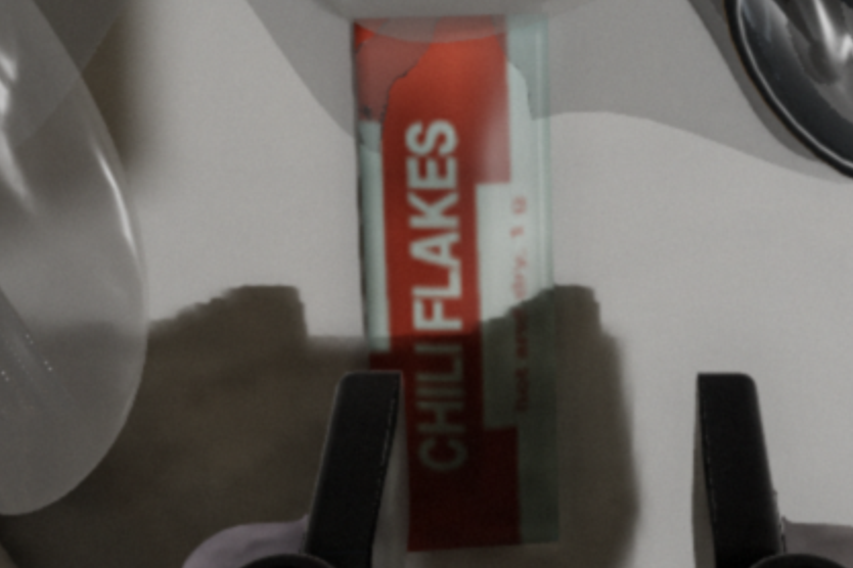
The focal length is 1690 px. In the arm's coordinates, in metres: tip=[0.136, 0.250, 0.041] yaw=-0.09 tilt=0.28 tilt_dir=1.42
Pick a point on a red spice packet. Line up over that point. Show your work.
Red spice packet: pixel (457, 131)
Going straight down, the gripper lands at: (550, 370)
Error right in the picture ≈ -0.012 m
Error up in the picture ≈ 0.033 m
Picture right, in the arm's axes = (cos(yaw), sin(yaw)) = (cos(-0.09), sin(-0.09)) = (0.996, -0.090)
Picture up, in the arm's axes = (-sin(yaw), cos(yaw)) = (0.090, 0.996)
Move = error right × picture right + error up × picture up = -0.012 × (0.996, -0.090) + 0.033 × (0.090, 0.996) = (-0.009, 0.034) m
Target = tip + move = (0.136, 0.250) + (-0.009, 0.034) = (0.127, 0.284) m
Distance to move = √((-0.009)² + 0.034²) = 0.035 m
Already lined up (within 0.02 m)? 0.035 ≥ 0.02, so no
